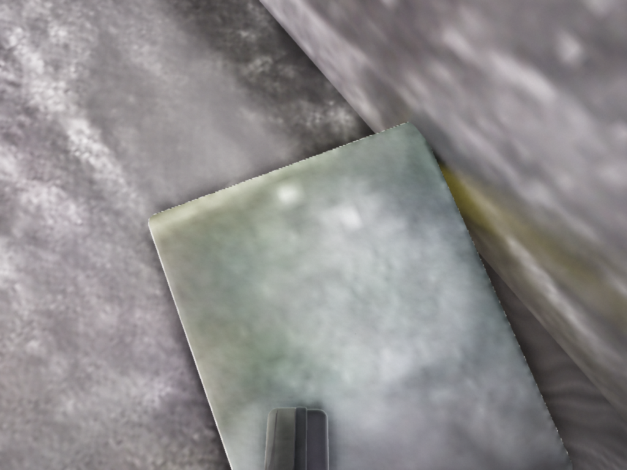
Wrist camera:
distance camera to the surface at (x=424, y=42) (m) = 0.108
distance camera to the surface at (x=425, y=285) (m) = 0.125
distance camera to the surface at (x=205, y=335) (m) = 0.122
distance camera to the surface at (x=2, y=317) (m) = 0.133
